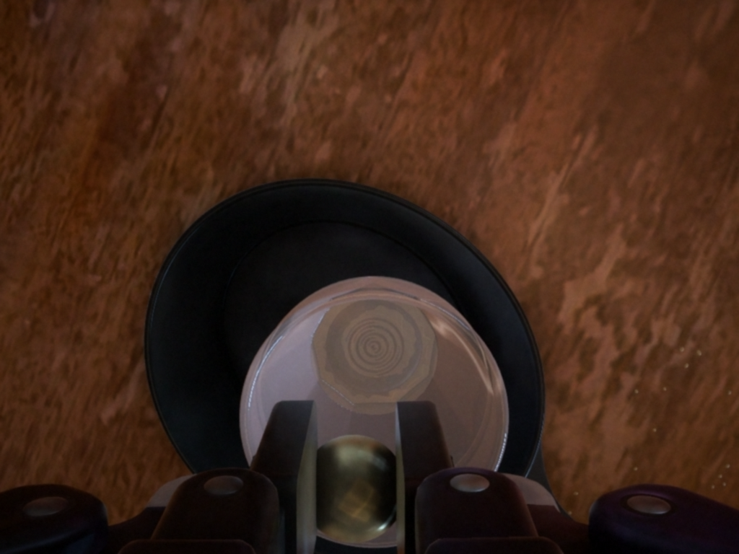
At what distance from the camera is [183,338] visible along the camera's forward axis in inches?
8.03

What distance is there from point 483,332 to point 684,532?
13.0 cm

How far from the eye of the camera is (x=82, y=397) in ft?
0.757

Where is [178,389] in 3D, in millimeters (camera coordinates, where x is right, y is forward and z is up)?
(-44, 199, -26)

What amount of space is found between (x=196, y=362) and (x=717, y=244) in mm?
137

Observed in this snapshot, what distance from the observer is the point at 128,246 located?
0.737 feet

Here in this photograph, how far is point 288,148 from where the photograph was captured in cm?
22.1

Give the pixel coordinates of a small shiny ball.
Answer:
(340, 490)

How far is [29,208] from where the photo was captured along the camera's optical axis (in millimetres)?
223

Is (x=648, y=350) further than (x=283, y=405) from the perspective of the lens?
Yes

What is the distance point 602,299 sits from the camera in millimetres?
226

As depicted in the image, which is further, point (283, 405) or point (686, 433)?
point (686, 433)

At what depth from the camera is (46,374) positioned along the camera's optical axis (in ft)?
0.754

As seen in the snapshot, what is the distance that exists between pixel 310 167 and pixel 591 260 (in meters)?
0.077

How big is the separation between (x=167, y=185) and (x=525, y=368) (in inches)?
4.01

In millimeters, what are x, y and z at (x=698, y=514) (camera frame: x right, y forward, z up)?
(34, 89, -25)

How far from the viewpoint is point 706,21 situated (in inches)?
8.48
